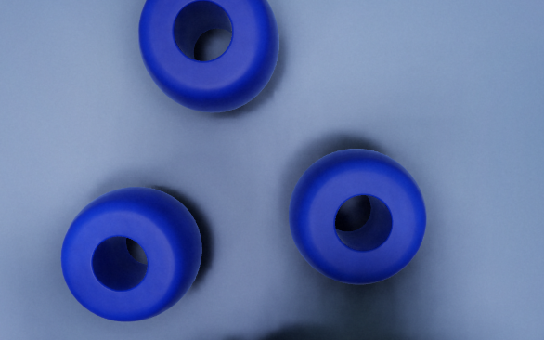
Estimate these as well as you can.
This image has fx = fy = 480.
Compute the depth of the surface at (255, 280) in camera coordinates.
11.4 cm, roughly.

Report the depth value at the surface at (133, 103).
Its depth is about 11.2 cm.

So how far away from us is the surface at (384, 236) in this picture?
Its depth is about 9.3 cm.

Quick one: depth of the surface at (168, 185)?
Estimated at 11.3 cm.

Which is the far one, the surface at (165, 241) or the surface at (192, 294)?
The surface at (192, 294) lies farther out.

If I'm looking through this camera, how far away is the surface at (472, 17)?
I'd estimate 11.0 cm.

